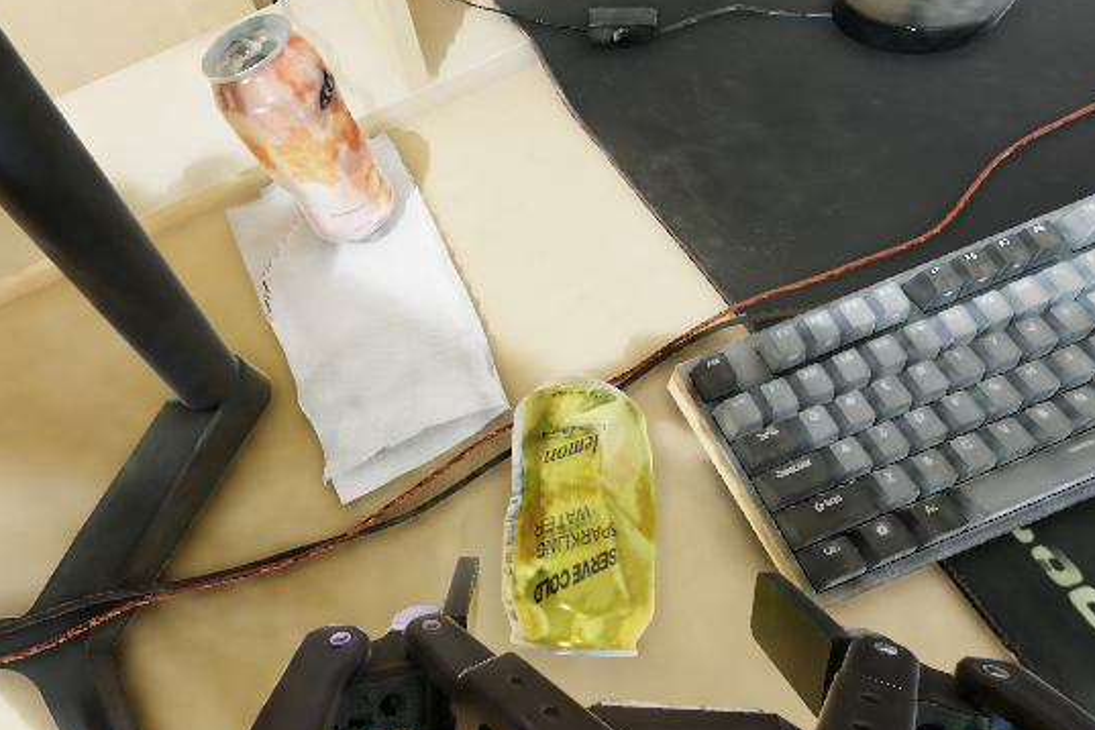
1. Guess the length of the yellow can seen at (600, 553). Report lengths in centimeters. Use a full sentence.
A ruler laid along the yellow can seen at (600, 553) would read about 11.7 centimetres.
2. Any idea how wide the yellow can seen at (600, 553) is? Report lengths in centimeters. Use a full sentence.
The breadth of the yellow can seen at (600, 553) is about 6.8 centimetres.
